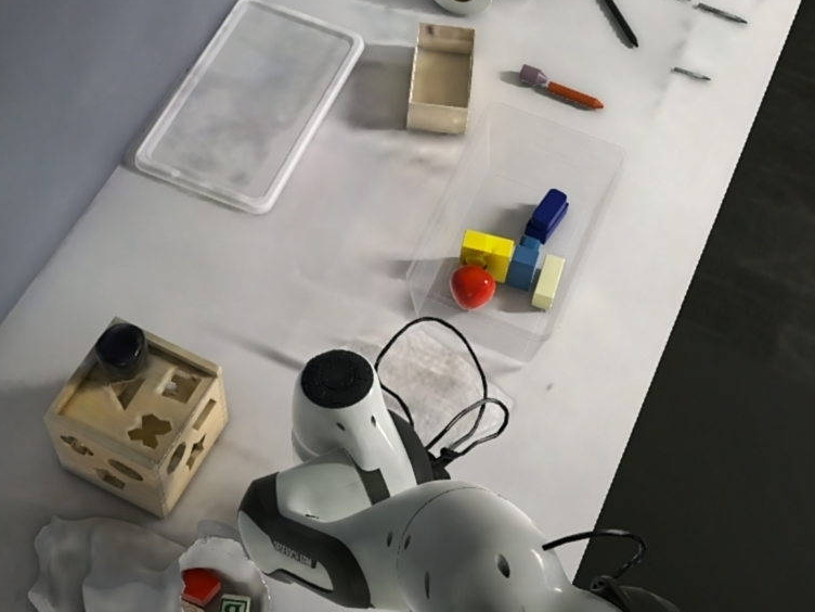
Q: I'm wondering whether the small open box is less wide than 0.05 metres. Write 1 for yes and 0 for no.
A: 0
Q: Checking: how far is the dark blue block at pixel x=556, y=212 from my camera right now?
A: 1.8 metres.
